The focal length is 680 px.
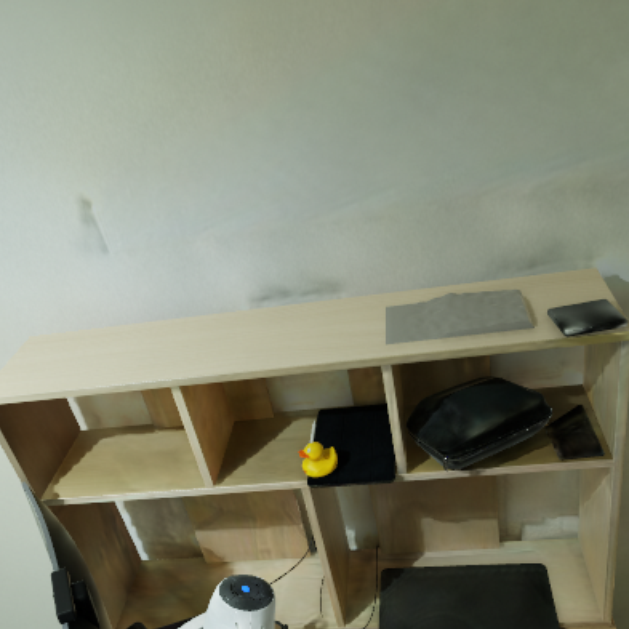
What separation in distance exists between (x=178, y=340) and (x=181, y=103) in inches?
17.70

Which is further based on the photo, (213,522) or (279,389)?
(213,522)

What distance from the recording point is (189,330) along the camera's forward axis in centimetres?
141.5

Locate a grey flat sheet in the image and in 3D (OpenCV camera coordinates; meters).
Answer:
[466,308], at (0.279, -0.009, 1.261)

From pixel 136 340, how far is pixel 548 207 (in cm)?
86.0

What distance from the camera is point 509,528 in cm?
173.4

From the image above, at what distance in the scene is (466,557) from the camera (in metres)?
1.68

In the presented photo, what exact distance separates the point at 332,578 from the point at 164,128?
100.6cm

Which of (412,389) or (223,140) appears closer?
(223,140)

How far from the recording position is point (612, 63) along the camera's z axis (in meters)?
1.20

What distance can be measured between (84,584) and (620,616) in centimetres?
151.2

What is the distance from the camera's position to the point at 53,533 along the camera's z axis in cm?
126.3

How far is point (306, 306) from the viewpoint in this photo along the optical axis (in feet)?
4.64

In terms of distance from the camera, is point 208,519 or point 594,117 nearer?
point 594,117

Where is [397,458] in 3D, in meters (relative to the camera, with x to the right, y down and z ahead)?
(0.161, 0.279, 1.294)

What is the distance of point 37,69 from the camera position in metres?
1.30

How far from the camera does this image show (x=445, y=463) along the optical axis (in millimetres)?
1226

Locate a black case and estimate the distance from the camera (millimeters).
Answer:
(444, 428), 1264 millimeters

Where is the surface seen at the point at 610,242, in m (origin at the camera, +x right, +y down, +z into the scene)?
(0.575, -0.136, 1.348)
